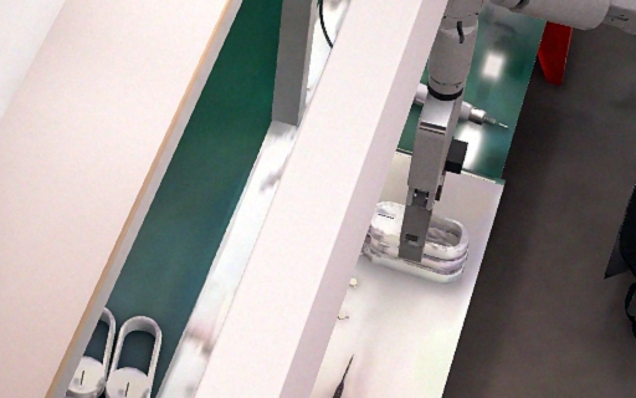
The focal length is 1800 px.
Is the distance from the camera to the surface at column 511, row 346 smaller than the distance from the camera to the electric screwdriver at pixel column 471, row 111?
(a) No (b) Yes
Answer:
(a) No
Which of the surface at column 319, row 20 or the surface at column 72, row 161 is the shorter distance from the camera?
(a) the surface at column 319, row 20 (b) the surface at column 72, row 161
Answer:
(b) the surface at column 72, row 161
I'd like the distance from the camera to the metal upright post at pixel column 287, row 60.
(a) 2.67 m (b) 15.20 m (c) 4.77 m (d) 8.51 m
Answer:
(a) 2.67 m
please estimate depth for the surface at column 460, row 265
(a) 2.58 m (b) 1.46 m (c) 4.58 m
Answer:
(a) 2.58 m
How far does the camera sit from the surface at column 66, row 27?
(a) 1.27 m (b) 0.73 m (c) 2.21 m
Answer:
(c) 2.21 m
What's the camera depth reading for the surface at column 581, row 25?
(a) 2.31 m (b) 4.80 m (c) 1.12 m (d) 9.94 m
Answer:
(a) 2.31 m
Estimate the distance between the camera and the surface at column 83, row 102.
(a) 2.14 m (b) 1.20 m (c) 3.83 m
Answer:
(a) 2.14 m
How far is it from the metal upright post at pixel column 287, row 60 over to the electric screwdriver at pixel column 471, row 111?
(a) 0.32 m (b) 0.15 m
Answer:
(a) 0.32 m
